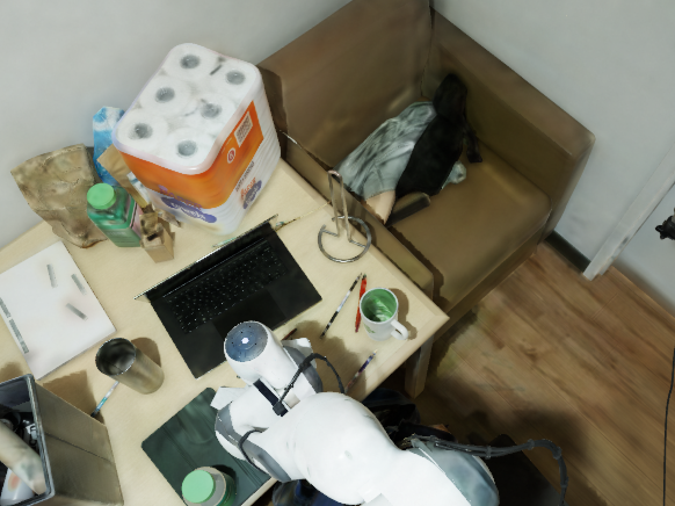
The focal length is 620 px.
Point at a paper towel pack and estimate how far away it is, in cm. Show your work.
Pixel: (191, 101)
Edges: (137, 95), (270, 177)
Span in the image = sqrt((270 - 137)^2 + (177 - 95)^2) = 156 px
Real span: about 36.9 cm
Distance = focal length * real span / span in the image = 620 * 36.9 / 156 = 146.7 cm
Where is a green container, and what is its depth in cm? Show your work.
Pixel: (122, 222)
Edges: (101, 231), (134, 198)
Span in the image = sqrt((134 - 101)^2 + (231 - 198)^2) = 47 px
Real span: about 10.9 cm
Distance = focal length * real span / span in the image = 620 * 10.9 / 47 = 143.8 cm
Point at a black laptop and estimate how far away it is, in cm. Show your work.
Pixel: (268, 289)
Edges: (169, 336), (296, 262)
Span in the image = sqrt((296 - 169)^2 + (336 - 262)^2) = 147 px
Real span: about 34.4 cm
Distance = focal length * real span / span in the image = 620 * 34.4 / 147 = 145.1 cm
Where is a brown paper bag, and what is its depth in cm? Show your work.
Pixel: (59, 192)
Edges: (45, 153), (92, 246)
Span in the image = sqrt((92 - 45)^2 + (246 - 153)^2) = 104 px
Real span: about 24.3 cm
Distance = focal length * real span / span in the image = 620 * 24.3 / 104 = 144.9 cm
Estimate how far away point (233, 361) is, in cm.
96.7
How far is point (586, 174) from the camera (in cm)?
199.5
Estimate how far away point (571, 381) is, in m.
2.24
